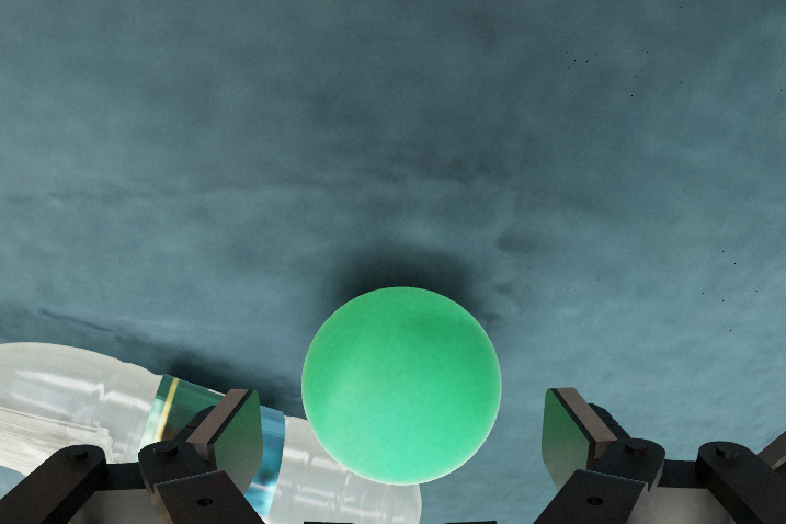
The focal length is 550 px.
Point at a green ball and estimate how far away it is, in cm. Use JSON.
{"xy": [398, 405], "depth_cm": 14.0}
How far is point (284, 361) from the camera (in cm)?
21.4
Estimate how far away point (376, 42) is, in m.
0.128
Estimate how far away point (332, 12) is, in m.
0.123
